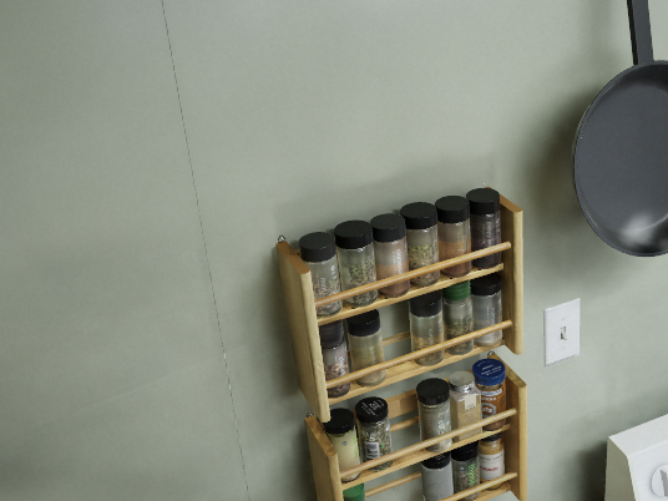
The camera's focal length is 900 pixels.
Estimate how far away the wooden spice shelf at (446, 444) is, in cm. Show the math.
Real size ≈ 33.5 cm
Edge pixels: (315, 485), (527, 419)
Size in pixels = √((527 - 315)² + (485 - 419)²) = 222 px
Distance from the camera = focal length · real size / size in pixels = 900 · 33.5 / 222 = 135.8 cm
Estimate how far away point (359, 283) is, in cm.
118.3
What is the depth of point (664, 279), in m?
1.53
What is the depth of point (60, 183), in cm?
103.9
